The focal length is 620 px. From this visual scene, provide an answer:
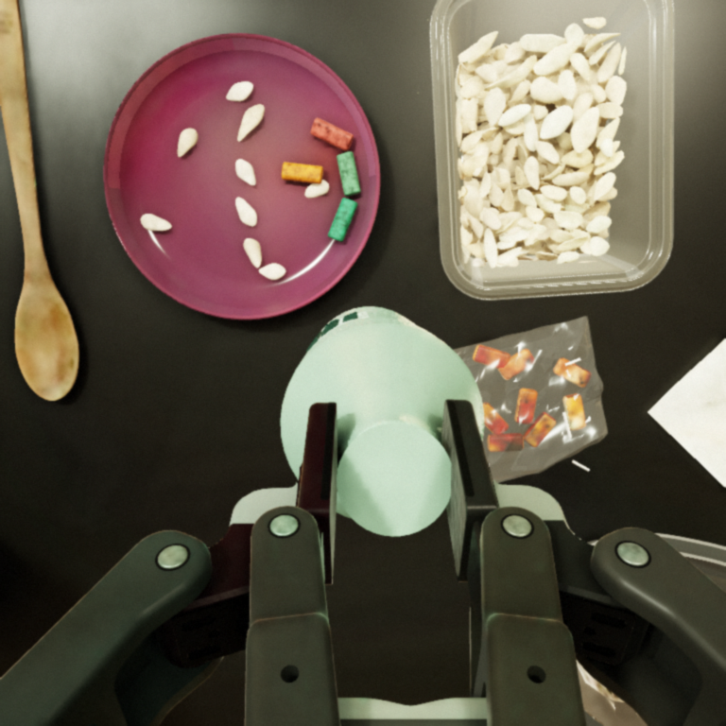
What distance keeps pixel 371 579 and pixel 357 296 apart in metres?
0.219

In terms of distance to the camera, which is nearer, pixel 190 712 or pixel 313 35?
pixel 313 35

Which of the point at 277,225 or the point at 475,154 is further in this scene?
the point at 277,225

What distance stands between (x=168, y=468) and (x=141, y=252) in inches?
6.39

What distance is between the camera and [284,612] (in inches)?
3.72

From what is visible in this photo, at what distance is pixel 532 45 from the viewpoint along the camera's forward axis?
39.4cm

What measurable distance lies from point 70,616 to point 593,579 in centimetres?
8.5

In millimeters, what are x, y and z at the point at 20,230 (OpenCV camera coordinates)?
(-248, -96, 452)

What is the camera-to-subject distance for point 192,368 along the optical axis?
1.524 feet

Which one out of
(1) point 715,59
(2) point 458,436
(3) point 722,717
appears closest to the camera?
(3) point 722,717

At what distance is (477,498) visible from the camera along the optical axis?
11.9 centimetres

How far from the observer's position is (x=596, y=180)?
1.373 ft

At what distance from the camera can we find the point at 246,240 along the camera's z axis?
44.0 centimetres

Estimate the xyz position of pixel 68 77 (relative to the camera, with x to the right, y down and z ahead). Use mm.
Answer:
(-206, -200, 436)

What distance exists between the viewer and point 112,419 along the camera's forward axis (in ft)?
1.546

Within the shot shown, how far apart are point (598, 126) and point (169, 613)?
41.9 cm

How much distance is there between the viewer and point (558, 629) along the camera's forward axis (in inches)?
3.47
